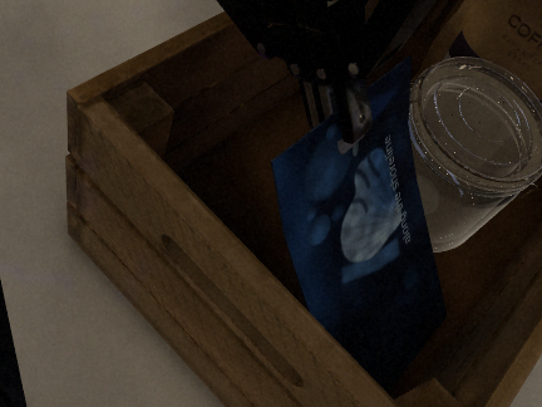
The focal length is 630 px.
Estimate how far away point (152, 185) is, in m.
0.253
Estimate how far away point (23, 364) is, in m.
0.326
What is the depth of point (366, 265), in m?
0.337
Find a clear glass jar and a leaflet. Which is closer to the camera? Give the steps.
Clear glass jar: at (464, 155), depth ≈ 35.8 cm
Leaflet: at (340, 222), depth ≈ 31.2 cm
Comparison: 31.2 < 35.8
Answer: leaflet
